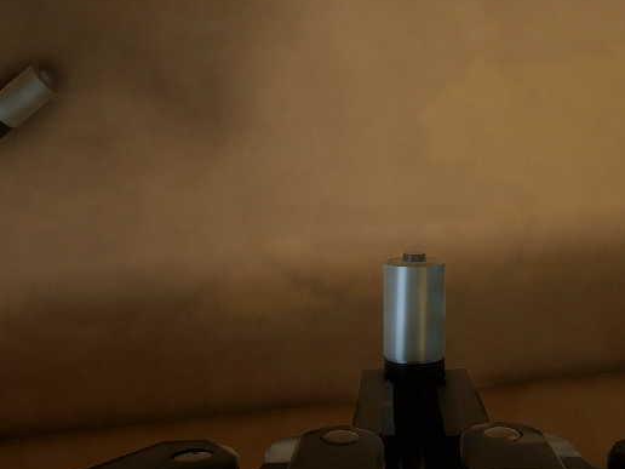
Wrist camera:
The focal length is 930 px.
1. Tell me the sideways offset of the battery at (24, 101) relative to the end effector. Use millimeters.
107 left
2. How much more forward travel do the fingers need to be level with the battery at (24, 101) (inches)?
3.8
